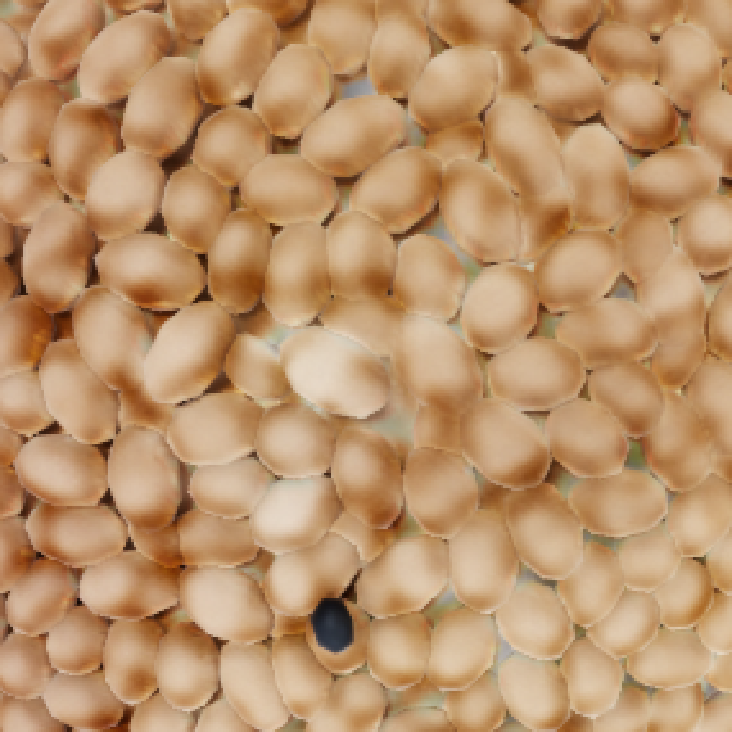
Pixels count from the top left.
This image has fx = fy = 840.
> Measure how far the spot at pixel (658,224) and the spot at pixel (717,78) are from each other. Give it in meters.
Measured point to point, the spot at pixel (658,224) and the spot at pixel (717,78) are 0.028 meters apart.
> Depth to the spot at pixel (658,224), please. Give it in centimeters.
The depth of the spot at pixel (658,224) is 12.6 centimeters.
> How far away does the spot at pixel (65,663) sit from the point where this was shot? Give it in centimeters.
Measured from the camera, the spot at pixel (65,663) is 12.5 centimeters away.
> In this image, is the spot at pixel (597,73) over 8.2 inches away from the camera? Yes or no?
No
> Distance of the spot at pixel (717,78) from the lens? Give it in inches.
The spot at pixel (717,78) appears at a camera distance of 4.9 inches.
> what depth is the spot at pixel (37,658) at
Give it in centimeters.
Relative to the camera, the spot at pixel (37,658) sits at a depth of 12.6 centimeters.
